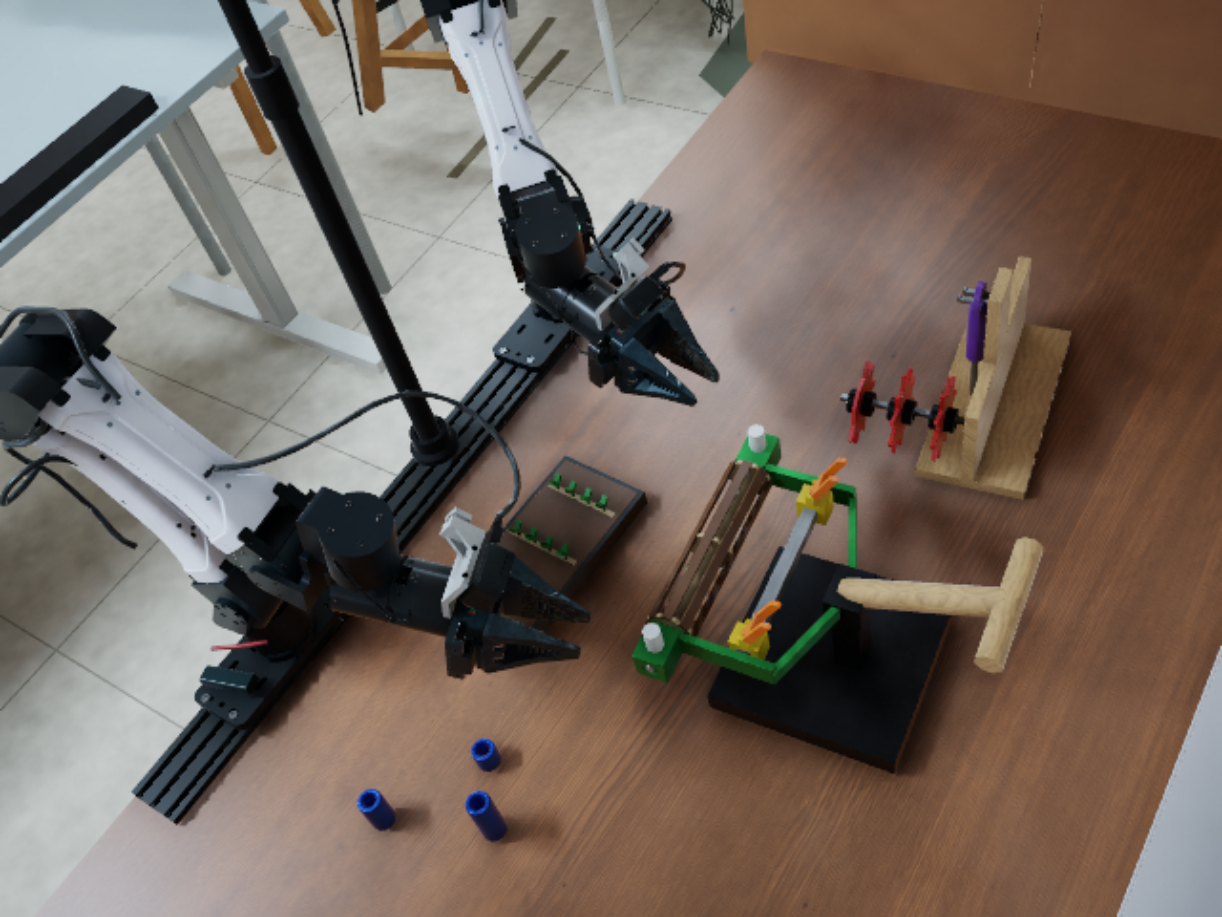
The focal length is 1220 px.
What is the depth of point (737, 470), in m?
1.068
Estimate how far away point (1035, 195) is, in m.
1.429
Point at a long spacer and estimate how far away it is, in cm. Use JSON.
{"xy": [478, 803], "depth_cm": 102.4}
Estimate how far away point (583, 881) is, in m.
1.013
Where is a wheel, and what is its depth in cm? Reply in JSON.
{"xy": [860, 407], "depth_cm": 117.9}
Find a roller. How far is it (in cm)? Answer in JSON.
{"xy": [705, 572], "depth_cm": 101.4}
